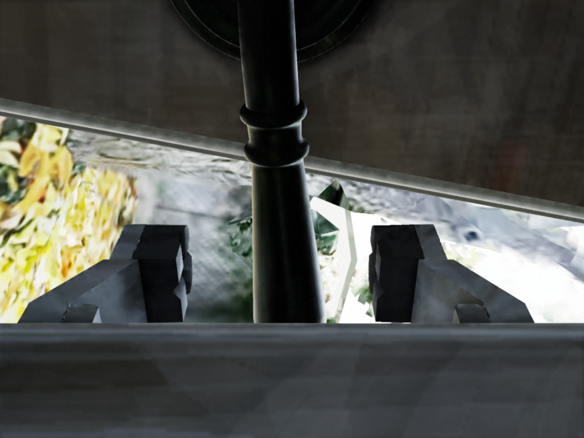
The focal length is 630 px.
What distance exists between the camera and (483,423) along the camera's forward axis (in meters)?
0.085

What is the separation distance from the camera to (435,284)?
0.132m

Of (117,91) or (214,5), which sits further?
(117,91)

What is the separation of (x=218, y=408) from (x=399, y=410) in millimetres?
25

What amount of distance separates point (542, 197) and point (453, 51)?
6.5 centimetres

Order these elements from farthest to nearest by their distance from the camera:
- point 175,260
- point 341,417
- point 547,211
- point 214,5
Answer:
point 547,211 → point 214,5 → point 175,260 → point 341,417

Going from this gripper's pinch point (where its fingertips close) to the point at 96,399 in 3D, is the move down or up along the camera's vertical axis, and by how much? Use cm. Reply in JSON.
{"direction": "down", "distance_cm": 1.9}

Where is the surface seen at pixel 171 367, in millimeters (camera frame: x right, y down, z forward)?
(-18, 22, 94)

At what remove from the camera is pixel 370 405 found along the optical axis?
88 mm

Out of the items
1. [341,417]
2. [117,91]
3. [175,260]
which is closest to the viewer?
[341,417]

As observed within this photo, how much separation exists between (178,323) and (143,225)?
0.159 ft

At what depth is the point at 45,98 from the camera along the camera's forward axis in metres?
0.211

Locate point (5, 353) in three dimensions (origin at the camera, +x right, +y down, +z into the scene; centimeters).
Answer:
(-4.4, 2.1, 9.6)

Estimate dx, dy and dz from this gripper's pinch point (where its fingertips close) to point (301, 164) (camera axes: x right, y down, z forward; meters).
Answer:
(0.005, -0.020, 0.001)

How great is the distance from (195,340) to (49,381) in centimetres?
2.2

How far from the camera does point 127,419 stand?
8.6 cm

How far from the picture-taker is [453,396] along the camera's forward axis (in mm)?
89

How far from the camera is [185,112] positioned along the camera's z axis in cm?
21.2

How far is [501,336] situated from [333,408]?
0.032m

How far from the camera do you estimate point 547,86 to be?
0.205m

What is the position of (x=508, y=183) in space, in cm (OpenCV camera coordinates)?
(7.7, -1.3, 22.3)

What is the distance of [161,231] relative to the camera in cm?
14.5

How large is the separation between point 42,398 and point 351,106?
0.483 feet

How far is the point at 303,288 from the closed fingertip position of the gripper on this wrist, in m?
0.019

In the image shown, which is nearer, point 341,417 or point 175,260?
point 341,417

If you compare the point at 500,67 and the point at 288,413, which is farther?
the point at 500,67

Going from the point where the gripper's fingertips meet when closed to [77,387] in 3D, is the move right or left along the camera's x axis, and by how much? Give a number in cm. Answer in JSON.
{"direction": "left", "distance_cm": 2.8}
